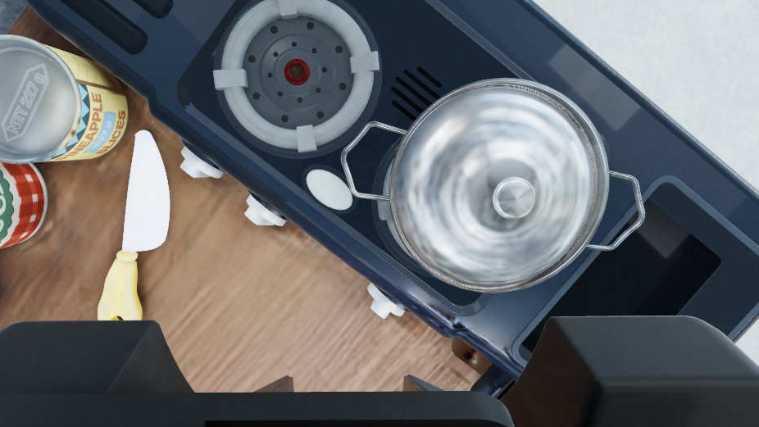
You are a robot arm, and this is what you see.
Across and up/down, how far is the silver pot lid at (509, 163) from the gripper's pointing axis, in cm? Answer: 6.7cm right, then 6.3cm up
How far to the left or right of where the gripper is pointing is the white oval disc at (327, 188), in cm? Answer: 1.0cm left
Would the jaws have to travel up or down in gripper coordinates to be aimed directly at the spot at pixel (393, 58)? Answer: up
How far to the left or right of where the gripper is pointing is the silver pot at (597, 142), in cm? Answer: 11.1cm right
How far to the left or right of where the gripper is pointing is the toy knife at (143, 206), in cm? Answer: 12.9cm left
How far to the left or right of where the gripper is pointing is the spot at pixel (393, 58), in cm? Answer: 2.5cm right
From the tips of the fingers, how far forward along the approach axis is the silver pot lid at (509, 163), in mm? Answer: 58mm
